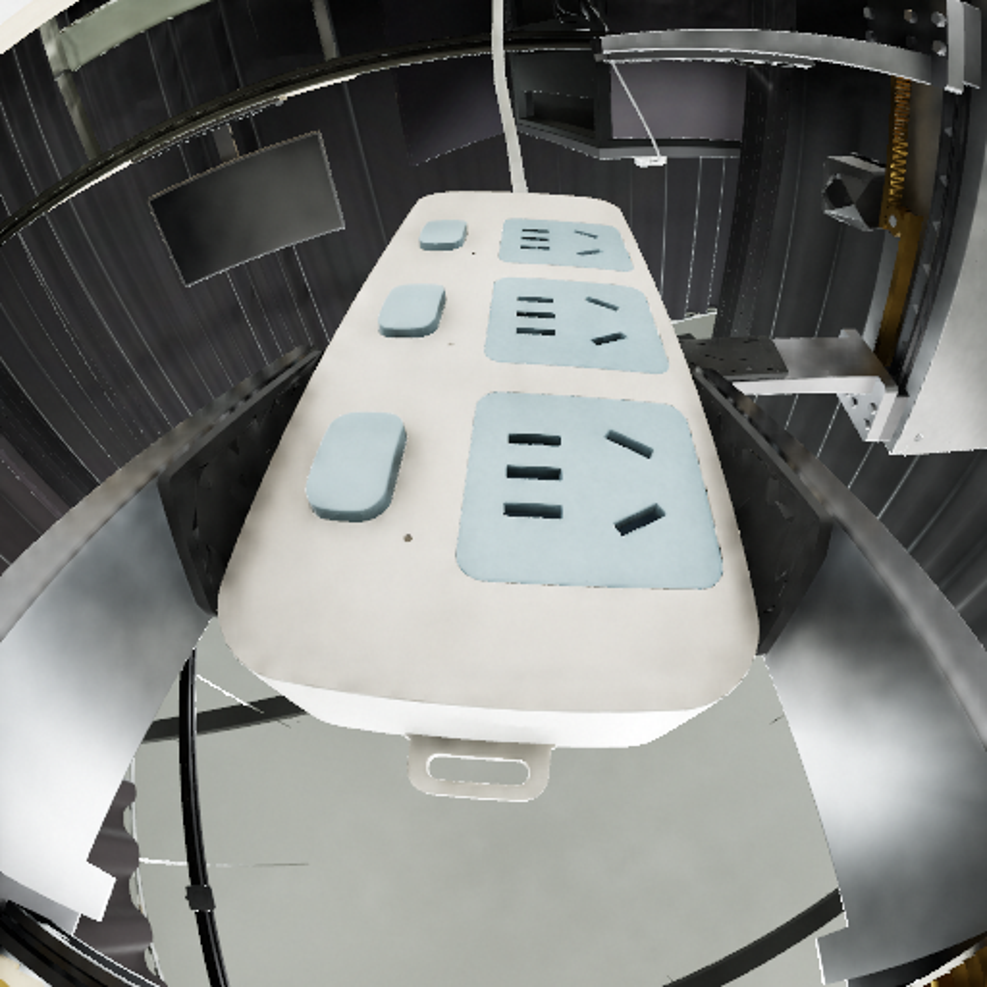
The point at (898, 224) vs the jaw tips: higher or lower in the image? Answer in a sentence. In the image, the point at (898, 224) appears higher than the jaw tips.
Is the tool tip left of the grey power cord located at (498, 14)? Nope
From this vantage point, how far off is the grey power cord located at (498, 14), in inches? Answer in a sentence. It's about 7.5 in away.
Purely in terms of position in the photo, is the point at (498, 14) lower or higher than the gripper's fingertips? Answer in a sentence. In the photo, the point at (498, 14) appears higher than the gripper's fingertips.
